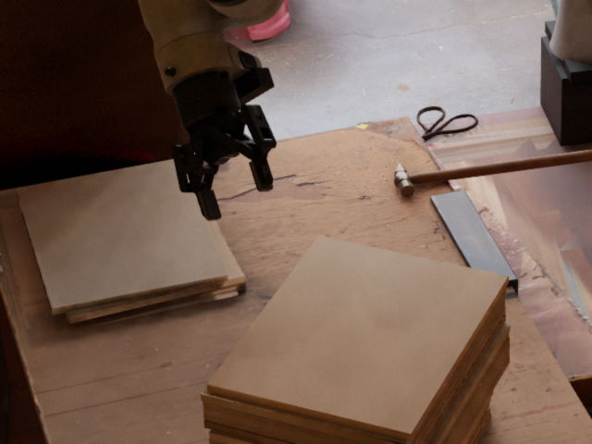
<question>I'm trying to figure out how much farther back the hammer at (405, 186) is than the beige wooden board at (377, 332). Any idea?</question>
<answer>2.1 ft</answer>
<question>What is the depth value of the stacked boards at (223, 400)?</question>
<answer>8.1 ft</answer>
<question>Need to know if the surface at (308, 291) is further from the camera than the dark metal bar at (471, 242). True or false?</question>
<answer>False</answer>
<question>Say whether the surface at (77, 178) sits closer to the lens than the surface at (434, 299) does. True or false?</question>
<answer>False</answer>
